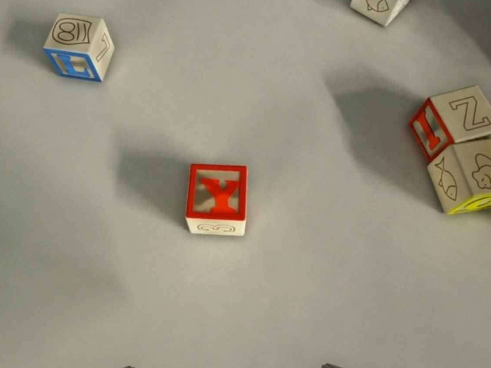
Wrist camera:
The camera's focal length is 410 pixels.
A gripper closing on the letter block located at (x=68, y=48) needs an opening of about 4.4 cm.
